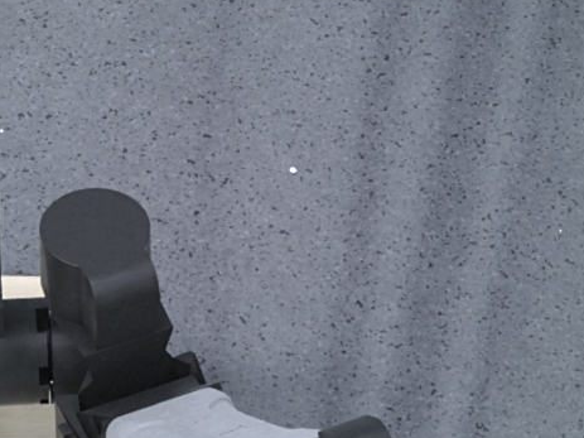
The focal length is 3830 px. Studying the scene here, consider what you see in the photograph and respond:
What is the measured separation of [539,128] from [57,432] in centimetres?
45.2

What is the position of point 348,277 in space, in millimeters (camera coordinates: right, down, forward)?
(33, 34, 2235)

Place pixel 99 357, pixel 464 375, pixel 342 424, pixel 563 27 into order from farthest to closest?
pixel 563 27 > pixel 464 375 > pixel 99 357 > pixel 342 424

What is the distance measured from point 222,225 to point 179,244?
2.9 cm

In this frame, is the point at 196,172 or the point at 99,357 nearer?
the point at 99,357

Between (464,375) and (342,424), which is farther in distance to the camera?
(464,375)

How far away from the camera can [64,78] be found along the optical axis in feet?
7.579

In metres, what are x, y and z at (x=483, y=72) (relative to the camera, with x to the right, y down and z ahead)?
(0.117, -0.089, 2.336)

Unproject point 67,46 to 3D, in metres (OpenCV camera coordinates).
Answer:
(-0.136, -0.105, 2.326)

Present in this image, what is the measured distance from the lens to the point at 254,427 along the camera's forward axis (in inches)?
72.21

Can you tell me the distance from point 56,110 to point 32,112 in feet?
0.048

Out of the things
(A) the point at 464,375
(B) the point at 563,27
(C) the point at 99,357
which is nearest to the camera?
(C) the point at 99,357

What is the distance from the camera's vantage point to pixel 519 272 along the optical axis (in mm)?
2246

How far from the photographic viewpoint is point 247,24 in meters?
2.346

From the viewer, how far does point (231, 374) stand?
86.09 inches

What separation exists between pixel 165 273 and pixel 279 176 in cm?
10.0

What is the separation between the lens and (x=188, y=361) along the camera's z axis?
199.7 centimetres

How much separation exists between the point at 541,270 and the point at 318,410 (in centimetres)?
16.9

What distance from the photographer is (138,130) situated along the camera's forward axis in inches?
90.15

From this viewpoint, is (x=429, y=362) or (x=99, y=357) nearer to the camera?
(x=99, y=357)

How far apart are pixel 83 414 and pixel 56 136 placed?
0.350 m

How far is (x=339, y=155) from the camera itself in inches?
90.12

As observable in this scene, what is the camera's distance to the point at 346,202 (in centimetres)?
226.8
